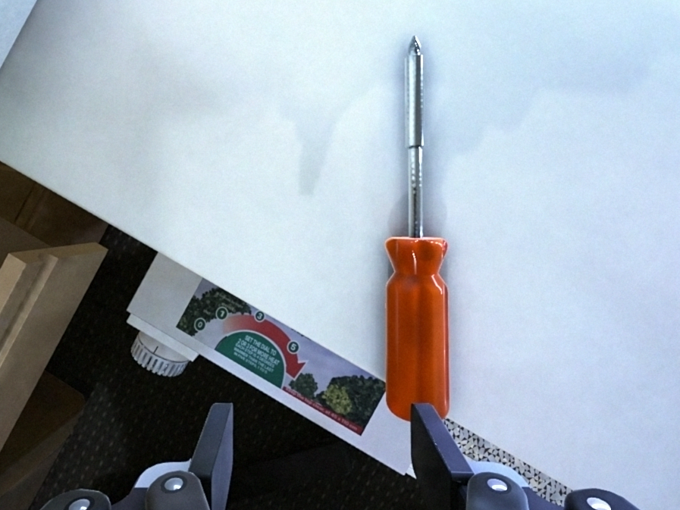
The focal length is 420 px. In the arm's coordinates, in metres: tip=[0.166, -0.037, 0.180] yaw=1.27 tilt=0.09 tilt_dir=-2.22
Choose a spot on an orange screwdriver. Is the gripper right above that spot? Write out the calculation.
Orange screwdriver: pixel (416, 270)
Going straight down, the gripper lands at: (323, 344)
Offset right in the picture ≈ 0.045 m
Offset up in the picture ≈ 0.045 m
Picture right, in the arm's axes = (cos(yaw), sin(yaw)) = (cos(1.27), sin(1.27)) = (0.296, 0.955)
Picture up, in the arm's axes = (-sin(yaw), cos(yaw)) = (-0.955, 0.296)
Move = offset right · picture right + offset up · picture up = 0.045 · (0.296, 0.955) + 0.045 · (-0.955, 0.296) = (-0.030, 0.056) m
New position = tip + move = (0.166, -0.037) + (-0.030, 0.056) = (0.136, 0.019) m
Distance to move = √((-0.030)² + 0.056²) = 0.064 m
Lined up (within 0.02 m)? 0.064 ≥ 0.02, so no
